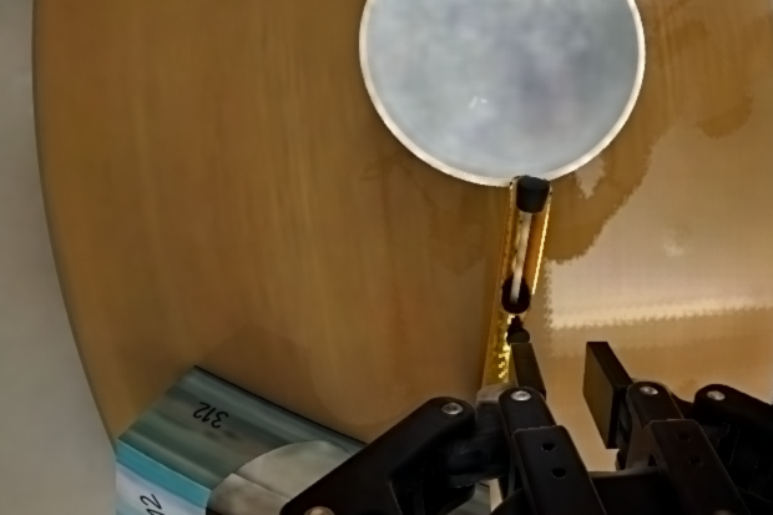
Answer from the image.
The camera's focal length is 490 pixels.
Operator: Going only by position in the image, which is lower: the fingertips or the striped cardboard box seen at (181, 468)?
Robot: In the image, the striped cardboard box seen at (181, 468) appears lower than the fingertips.
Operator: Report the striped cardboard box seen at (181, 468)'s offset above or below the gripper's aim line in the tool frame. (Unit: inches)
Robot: In the end effector's frame, the vertical correction needed to align with the striped cardboard box seen at (181, 468) is 3.3 in down.
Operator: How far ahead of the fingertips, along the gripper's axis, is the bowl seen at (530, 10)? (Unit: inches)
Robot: It's 4.2 in.
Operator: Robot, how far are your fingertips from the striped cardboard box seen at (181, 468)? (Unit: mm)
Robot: approx 203 mm
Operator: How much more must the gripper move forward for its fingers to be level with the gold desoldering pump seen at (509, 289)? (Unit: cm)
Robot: Something like 8.1 cm.
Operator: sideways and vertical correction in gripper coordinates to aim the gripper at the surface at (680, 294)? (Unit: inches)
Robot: In the tool frame, pointing the fingers straight at the surface at (680, 294) calls for a shift of 4.1 in to the right and 0.4 in down.
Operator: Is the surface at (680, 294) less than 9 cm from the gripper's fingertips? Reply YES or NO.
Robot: NO
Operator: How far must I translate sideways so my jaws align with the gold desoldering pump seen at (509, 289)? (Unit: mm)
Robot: 11 mm to the left to line up with the gold desoldering pump seen at (509, 289).
